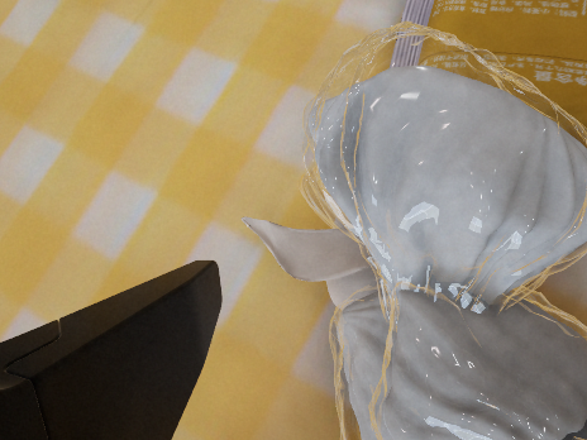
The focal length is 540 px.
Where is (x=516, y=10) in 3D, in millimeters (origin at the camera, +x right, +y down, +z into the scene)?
(71, -67, 161)

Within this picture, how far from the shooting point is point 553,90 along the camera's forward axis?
0.478 ft

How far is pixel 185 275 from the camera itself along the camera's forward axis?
0.102 m

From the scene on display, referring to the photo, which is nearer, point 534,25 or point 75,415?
point 75,415

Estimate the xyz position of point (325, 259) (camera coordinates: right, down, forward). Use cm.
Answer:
(0.8, 1.0, 13.5)

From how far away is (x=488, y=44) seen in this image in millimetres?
160

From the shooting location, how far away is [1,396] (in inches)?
2.41

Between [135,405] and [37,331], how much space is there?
18 millimetres

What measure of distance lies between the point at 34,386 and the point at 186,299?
0.111ft

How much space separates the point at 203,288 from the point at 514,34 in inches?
4.83

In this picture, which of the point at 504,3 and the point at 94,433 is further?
the point at 504,3

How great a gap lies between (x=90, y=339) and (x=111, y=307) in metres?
0.012

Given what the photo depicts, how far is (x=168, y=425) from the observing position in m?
0.094

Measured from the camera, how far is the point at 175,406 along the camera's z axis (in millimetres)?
96

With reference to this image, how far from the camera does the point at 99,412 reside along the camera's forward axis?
0.251 feet

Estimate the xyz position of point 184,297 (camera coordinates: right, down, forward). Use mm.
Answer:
(-18, 13, 97)

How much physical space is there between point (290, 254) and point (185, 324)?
0.148 feet

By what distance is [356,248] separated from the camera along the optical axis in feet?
0.438

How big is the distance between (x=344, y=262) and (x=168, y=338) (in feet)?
0.172

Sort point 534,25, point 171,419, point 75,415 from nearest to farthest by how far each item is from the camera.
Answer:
point 75,415, point 171,419, point 534,25

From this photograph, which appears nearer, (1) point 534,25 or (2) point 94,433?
(2) point 94,433

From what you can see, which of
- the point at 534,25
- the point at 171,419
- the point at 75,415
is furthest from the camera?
the point at 534,25

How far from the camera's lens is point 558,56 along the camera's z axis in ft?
0.492
